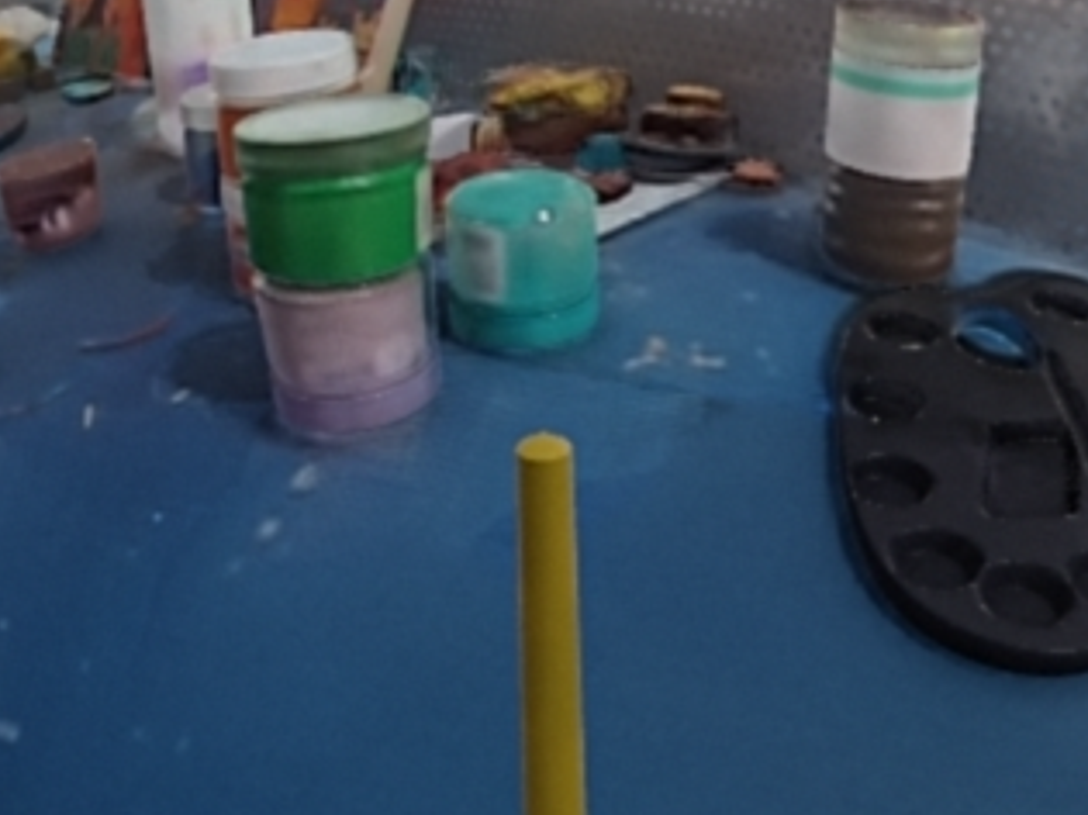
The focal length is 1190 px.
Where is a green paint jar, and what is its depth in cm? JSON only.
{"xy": [322, 236], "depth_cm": 36.0}
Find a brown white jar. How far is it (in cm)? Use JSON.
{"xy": [920, 46], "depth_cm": 43.3}
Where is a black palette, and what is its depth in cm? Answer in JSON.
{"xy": [1055, 550], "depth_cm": 32.2}
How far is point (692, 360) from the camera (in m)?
0.442
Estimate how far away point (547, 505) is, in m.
0.069
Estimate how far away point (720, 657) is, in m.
0.307
